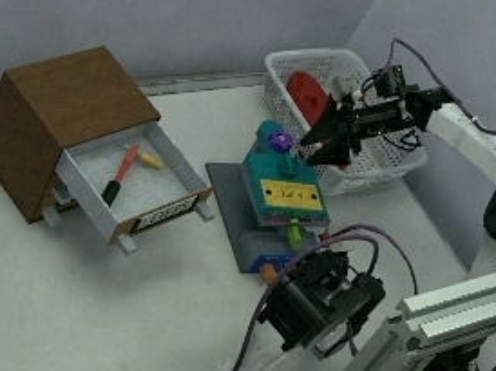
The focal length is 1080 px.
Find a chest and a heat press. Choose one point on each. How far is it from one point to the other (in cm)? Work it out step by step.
Chest: at (82, 145), depth ≈ 180.5 cm
Heat press: at (228, 185), depth ≈ 211.5 cm
Offset in the image plane ≈ 25.9 cm
Depth offset = 211.5 - 180.5 = 31.0 cm
Total distance = √(offset in the image plane² + depth offset²) = √(25.9² + 31.0²) = 40.4 cm
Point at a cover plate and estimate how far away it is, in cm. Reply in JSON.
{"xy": [292, 199], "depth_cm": 196.7}
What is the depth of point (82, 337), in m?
1.75
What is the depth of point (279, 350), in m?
1.46
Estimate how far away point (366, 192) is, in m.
2.28
